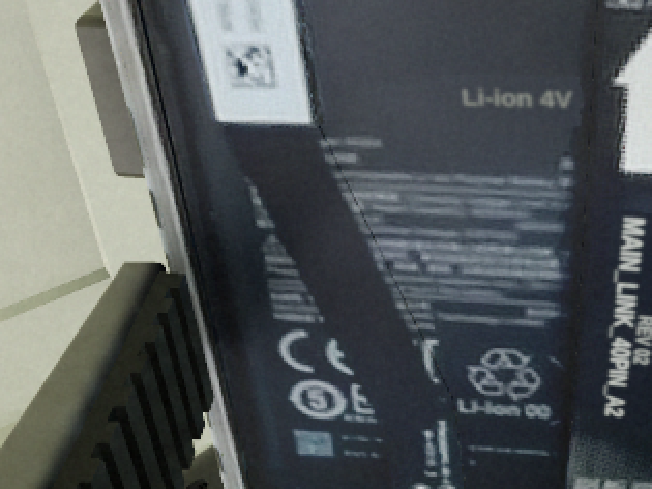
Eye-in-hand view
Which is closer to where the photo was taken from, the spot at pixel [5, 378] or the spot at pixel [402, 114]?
That's the spot at pixel [402, 114].
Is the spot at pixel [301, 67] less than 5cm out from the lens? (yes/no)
no
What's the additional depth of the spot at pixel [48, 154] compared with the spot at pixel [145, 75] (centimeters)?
Approximately 66.8cm.
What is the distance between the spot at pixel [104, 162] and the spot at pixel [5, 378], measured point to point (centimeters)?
About 21.6cm.
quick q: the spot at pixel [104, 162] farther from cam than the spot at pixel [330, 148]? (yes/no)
yes
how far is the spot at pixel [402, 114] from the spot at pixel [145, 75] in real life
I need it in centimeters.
Around 2.8cm, point to point.
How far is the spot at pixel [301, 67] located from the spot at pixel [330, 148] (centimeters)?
Roughly 1.0cm.
